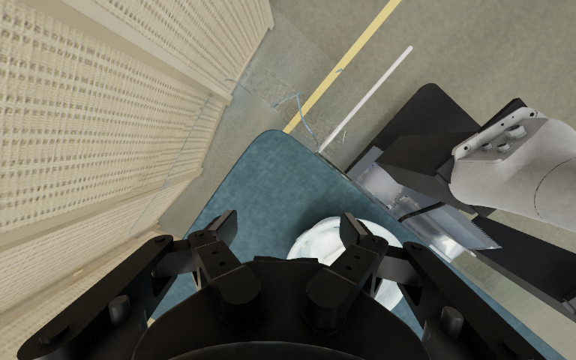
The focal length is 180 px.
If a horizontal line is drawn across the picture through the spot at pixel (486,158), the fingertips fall below it.
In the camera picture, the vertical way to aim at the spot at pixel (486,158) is up.
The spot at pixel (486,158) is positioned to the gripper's right.
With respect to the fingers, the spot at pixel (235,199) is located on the left.
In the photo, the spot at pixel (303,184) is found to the right of the gripper.
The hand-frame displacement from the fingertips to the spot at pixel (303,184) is 3.1 centimeters to the right, 3.9 centimeters down and 28.3 centimeters forward.
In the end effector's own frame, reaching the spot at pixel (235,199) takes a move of 14.2 centimeters to the left, 8.2 centimeters down and 29.0 centimeters forward.
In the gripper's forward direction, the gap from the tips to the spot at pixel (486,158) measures 20.4 centimeters.
